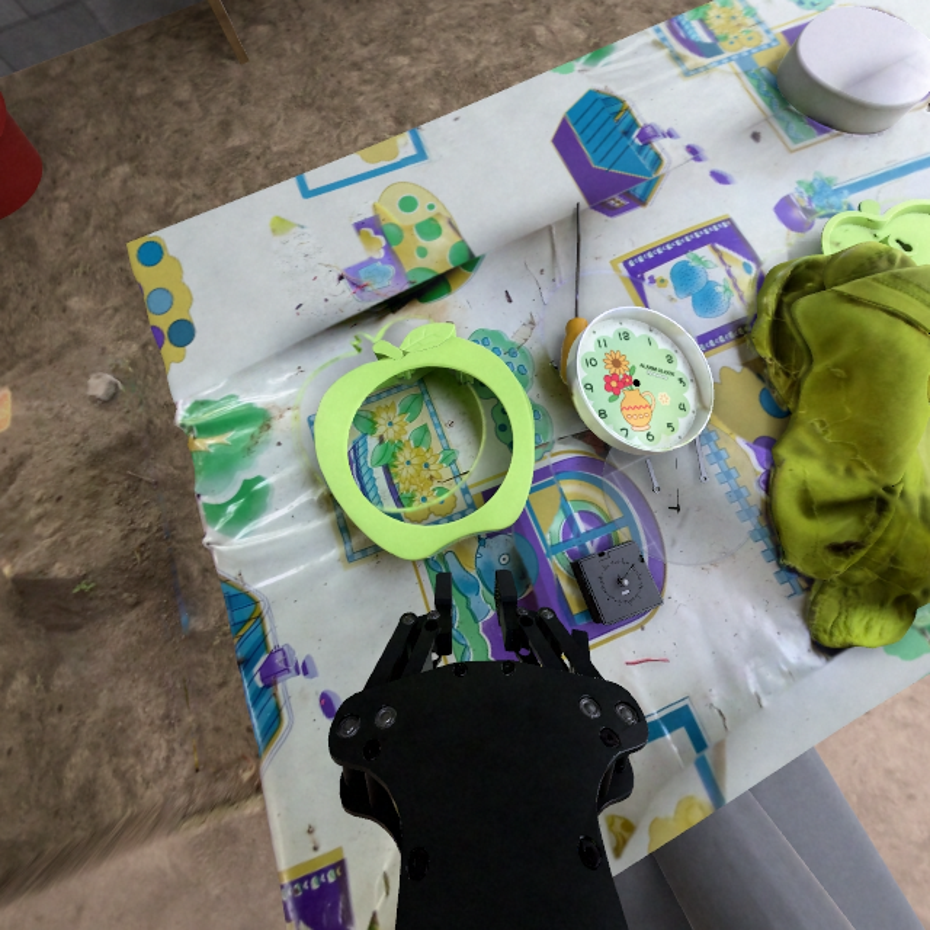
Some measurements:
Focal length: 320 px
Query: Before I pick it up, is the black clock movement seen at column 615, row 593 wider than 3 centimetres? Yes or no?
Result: Yes
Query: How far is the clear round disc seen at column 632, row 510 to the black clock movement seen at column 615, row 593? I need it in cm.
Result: 6.7
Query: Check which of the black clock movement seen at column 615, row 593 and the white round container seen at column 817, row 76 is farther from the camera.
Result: white round container
